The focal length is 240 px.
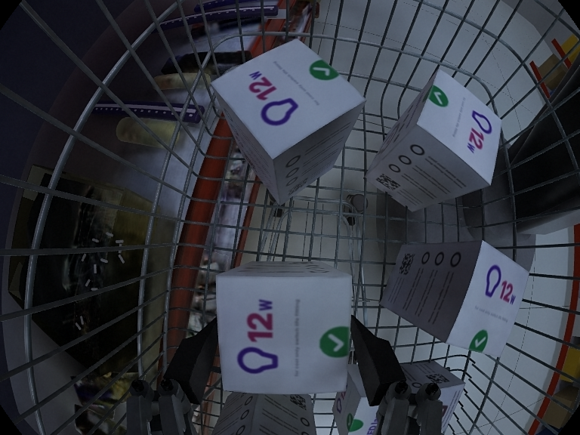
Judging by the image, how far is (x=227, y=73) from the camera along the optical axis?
0.397 ft

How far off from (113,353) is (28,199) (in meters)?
0.339

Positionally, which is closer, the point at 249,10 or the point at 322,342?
the point at 322,342

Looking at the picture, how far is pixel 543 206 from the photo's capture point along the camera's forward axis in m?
0.264

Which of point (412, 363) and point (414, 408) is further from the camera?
point (412, 363)

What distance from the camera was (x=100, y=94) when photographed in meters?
0.081

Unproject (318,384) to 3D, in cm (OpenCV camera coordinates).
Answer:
(1.5, 8.6, 10.1)

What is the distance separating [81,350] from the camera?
0.570ft

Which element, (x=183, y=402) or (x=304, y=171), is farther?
(x=304, y=171)

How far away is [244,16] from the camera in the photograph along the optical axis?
12.51 inches

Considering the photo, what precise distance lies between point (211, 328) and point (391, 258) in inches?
20.67

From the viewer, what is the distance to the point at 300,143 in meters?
0.117

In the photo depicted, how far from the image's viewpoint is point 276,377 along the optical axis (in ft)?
0.333

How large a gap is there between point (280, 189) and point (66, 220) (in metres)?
0.280

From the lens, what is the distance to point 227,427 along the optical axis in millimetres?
133

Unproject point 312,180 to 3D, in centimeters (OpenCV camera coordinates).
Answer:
(2.1, -3.5, 22.3)

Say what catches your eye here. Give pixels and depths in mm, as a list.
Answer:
- white box (302, 316): 106 mm
- wire shopping cart (349, 217): 633 mm

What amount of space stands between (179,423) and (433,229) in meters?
0.522
